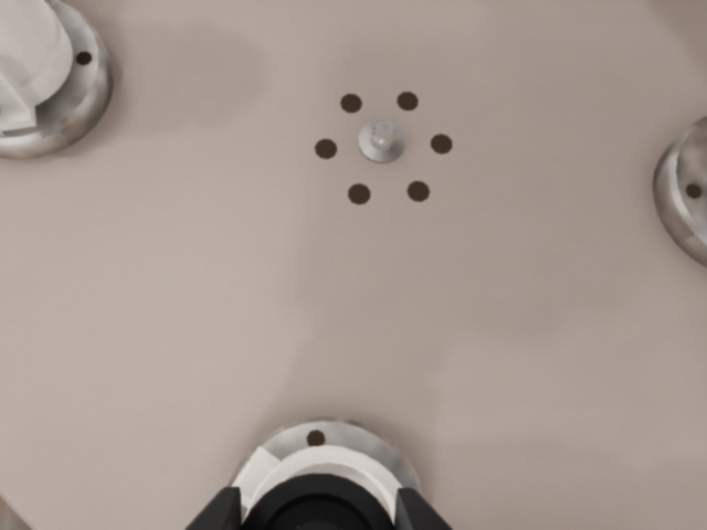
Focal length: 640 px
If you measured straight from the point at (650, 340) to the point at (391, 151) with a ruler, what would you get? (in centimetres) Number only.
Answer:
10.1
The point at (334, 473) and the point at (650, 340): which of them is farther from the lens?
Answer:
point at (650, 340)
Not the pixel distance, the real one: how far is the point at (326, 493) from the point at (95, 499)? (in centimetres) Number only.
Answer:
9.4
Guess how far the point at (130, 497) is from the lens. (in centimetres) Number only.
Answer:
17.7
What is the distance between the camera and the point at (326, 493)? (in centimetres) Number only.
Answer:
11.4
